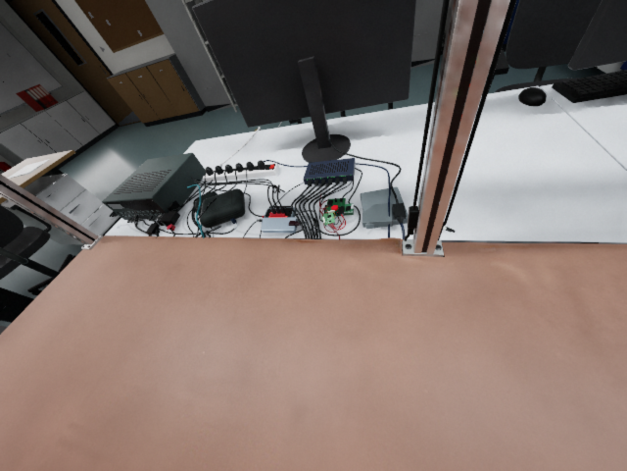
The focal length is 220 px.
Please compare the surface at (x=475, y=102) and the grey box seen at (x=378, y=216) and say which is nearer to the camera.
the surface at (x=475, y=102)
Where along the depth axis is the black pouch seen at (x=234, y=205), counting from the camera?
709mm
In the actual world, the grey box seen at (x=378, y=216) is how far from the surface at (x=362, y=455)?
456mm
